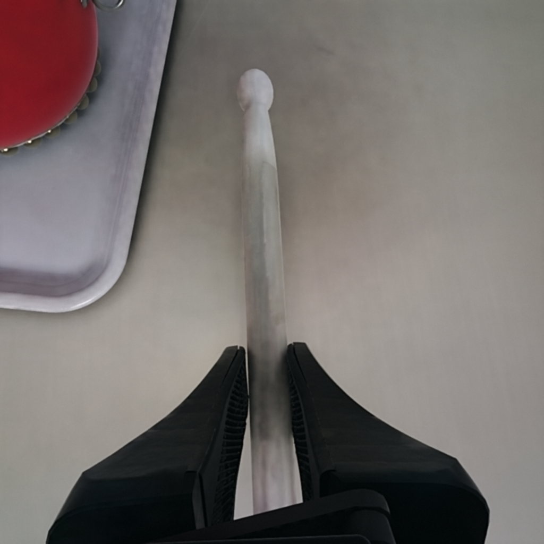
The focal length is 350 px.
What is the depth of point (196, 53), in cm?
22.4
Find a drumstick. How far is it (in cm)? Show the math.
Position in the image: (261, 306)
Edge pixels: (244, 292), (284, 290)
Size in pixels = √((284 - 244)² + (292 - 290)²) = 40 px
True size ≈ 1.4 cm
Depth = focal length × true size / size in pixels = 350 × 1.4 / 40 = 12.2 cm
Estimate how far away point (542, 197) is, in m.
0.221
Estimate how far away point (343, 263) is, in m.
0.202
